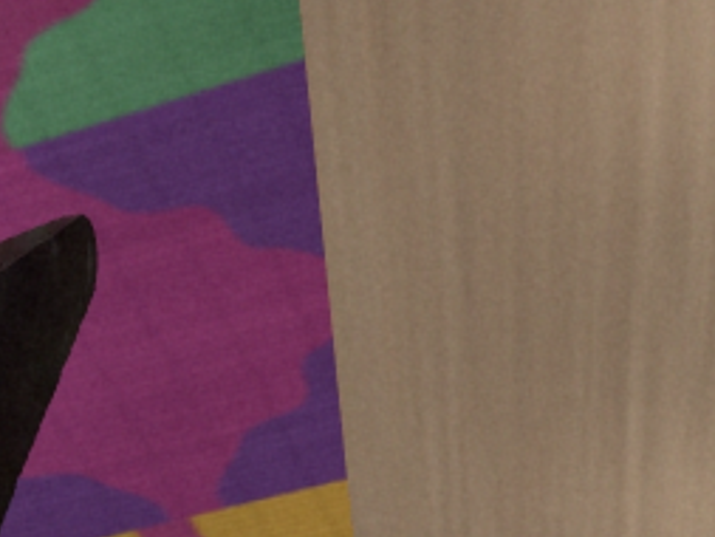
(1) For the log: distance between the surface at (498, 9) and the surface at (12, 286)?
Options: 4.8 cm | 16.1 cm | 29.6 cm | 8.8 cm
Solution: 8.8 cm
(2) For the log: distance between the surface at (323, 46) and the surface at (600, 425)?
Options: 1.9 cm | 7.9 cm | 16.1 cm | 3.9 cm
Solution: 7.9 cm
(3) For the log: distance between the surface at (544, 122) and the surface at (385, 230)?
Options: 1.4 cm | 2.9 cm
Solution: 2.9 cm
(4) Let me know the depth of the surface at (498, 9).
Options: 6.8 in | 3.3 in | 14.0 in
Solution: 6.8 in
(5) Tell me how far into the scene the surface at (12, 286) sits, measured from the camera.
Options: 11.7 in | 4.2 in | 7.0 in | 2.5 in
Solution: 4.2 in
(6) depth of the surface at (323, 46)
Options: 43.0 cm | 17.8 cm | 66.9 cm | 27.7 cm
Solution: 17.8 cm
